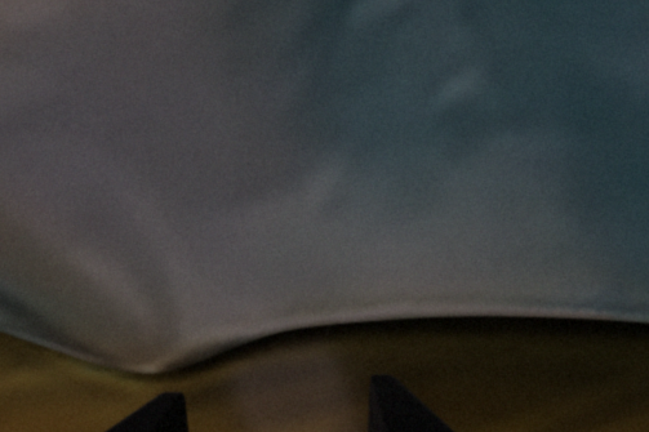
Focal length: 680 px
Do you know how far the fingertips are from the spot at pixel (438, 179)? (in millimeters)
roughly 51 mm
